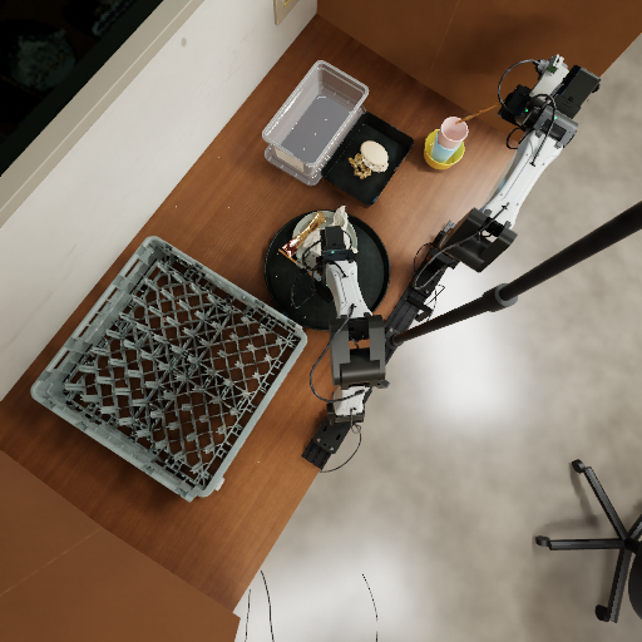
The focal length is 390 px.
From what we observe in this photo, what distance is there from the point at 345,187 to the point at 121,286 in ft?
2.27

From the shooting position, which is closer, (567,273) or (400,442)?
(400,442)

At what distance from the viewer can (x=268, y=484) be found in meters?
1.02

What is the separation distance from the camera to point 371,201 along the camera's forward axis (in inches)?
46.66

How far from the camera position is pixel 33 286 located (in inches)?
35.34

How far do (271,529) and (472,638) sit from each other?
1.27 metres

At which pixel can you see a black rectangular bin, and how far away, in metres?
(399, 148), 1.223 metres

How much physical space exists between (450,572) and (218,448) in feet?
4.21

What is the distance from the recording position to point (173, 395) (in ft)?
3.30

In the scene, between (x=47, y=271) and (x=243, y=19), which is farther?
(x=243, y=19)

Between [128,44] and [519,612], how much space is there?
2345mm

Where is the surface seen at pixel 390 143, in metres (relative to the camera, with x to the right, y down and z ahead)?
(0.216, -0.551, 1.225)

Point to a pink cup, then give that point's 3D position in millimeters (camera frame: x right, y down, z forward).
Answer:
(459, 132), at (401, -546, 1141)

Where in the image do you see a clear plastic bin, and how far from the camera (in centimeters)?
(325,108), 123.0 centimeters

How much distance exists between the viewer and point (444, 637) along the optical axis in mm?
1637

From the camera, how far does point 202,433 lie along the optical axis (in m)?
1.03

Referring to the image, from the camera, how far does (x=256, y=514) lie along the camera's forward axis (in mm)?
1008

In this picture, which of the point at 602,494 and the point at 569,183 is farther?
the point at 569,183

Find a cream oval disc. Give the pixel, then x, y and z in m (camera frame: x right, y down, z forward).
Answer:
[369, 153], at (0.144, -0.498, 1.175)

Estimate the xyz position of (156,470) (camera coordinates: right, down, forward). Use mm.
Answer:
(-391, 356, 936)

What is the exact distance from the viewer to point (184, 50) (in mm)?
894

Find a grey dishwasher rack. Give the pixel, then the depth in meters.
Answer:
(50, 395), 0.975 meters
